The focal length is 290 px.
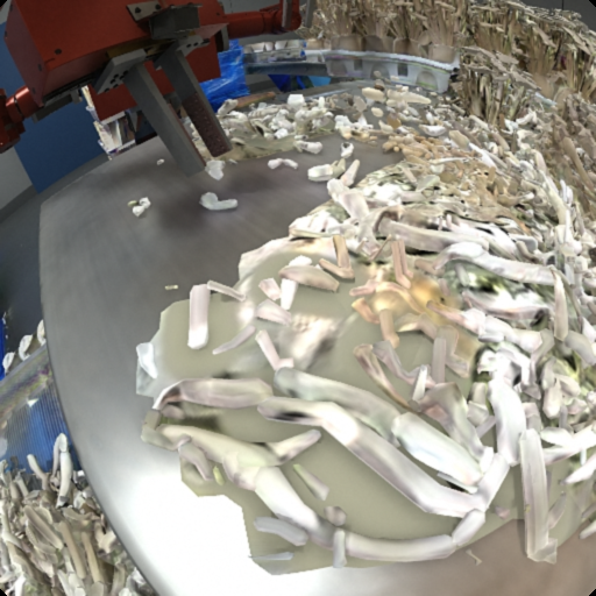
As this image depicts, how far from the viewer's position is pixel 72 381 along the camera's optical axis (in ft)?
0.435

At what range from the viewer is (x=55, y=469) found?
215 mm

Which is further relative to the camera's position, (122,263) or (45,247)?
(45,247)

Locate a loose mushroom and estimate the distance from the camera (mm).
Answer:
(211, 204), 225 mm

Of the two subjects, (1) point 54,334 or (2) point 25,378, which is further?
(2) point 25,378

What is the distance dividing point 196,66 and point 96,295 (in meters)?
0.611

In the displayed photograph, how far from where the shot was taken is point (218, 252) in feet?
0.625

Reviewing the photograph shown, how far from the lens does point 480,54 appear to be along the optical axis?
0.975ft

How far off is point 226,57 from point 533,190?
1.753m

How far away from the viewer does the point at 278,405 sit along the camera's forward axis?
11.2 cm

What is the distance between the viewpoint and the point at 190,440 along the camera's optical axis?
0.105m

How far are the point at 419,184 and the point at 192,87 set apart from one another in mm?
201

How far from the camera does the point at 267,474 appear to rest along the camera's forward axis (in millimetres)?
95

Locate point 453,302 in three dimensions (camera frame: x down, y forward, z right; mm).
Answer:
(2, 147, 89)

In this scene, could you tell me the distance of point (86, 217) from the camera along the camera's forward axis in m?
0.256

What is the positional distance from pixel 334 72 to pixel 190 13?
31.28 inches

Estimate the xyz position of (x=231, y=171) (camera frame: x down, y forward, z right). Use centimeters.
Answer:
(-13.0, 27.0, -6.9)
